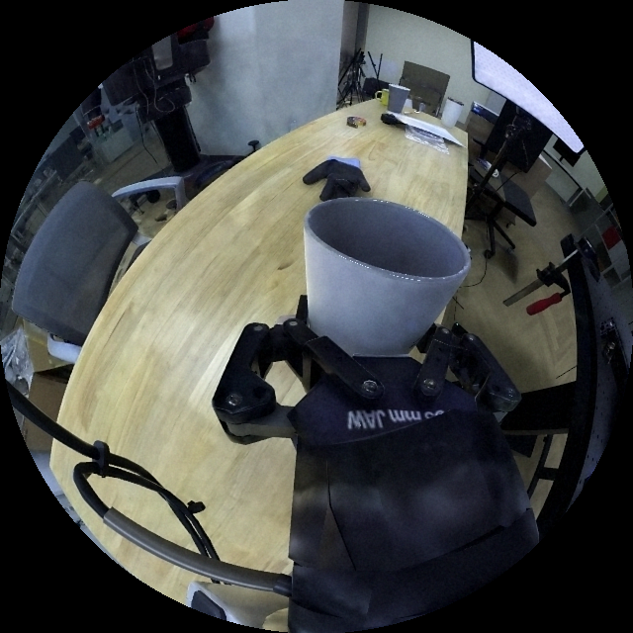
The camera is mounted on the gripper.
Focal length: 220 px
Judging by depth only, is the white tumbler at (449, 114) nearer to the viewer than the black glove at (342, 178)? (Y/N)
N
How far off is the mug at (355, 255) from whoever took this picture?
149 mm
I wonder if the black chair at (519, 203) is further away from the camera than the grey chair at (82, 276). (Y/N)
Y
